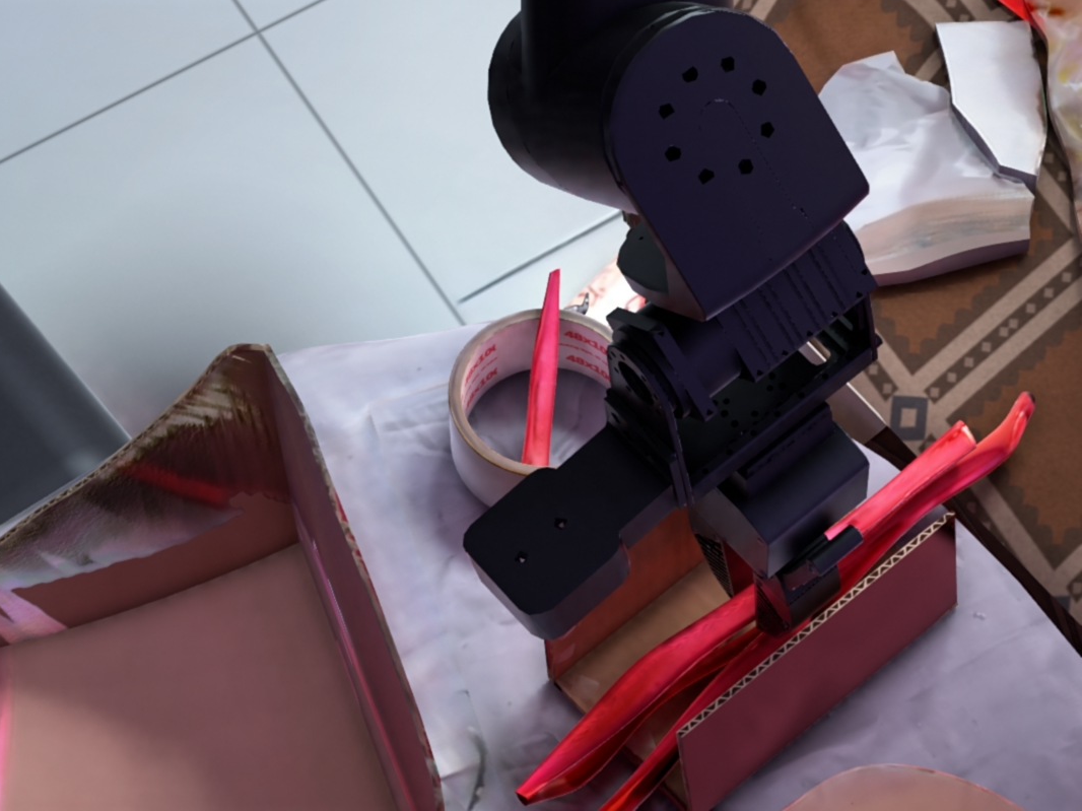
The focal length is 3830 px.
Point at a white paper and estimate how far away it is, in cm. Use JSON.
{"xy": [1002, 68], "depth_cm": 179.1}
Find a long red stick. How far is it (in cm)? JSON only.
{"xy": [618, 702], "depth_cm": 158.5}
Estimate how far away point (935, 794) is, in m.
1.48
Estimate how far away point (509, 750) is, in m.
1.62
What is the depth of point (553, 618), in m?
1.43
